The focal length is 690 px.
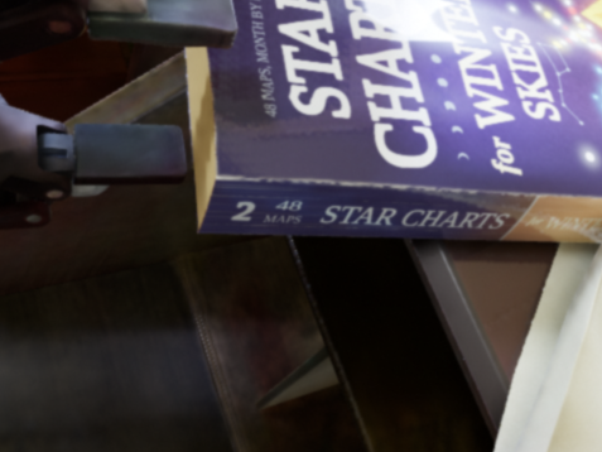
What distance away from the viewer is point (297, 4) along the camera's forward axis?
237 millimetres

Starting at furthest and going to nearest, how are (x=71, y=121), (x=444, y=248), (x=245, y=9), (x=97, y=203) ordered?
(x=97, y=203), (x=71, y=121), (x=444, y=248), (x=245, y=9)

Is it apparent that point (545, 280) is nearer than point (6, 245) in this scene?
Yes

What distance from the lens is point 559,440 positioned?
21.0 cm

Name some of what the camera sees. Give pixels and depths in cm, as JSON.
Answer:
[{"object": "thick book", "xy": [444, 115], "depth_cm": 23.5}]

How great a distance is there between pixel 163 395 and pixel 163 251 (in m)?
0.10

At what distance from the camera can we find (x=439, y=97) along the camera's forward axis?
0.782 feet

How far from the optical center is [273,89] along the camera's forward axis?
215 millimetres

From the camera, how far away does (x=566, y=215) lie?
251mm

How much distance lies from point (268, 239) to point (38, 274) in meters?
0.16

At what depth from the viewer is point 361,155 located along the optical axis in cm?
21.6

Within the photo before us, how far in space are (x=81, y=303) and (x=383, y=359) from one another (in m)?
0.21

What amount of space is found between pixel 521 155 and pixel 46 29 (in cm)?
15.8

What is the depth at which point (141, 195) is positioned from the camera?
0.38 metres

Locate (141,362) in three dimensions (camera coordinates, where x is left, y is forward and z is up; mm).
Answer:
(102, 449, -88)

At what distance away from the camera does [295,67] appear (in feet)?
0.73

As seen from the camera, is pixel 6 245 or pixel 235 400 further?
pixel 235 400

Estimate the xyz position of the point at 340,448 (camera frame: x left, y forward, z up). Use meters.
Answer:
(-0.026, 0.464, -0.148)
